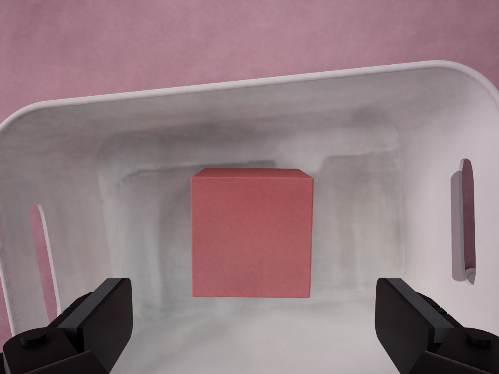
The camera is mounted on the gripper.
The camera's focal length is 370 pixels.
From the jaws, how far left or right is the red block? 0.005 metres left
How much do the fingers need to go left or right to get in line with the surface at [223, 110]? 0.017 metres left
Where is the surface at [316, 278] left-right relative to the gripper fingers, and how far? 0.051 metres right
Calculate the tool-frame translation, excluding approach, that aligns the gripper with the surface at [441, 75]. 0.091 metres right, then 0.088 metres up
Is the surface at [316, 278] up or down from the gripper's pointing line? down
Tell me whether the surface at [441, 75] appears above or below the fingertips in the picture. above
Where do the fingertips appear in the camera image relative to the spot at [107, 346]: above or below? above
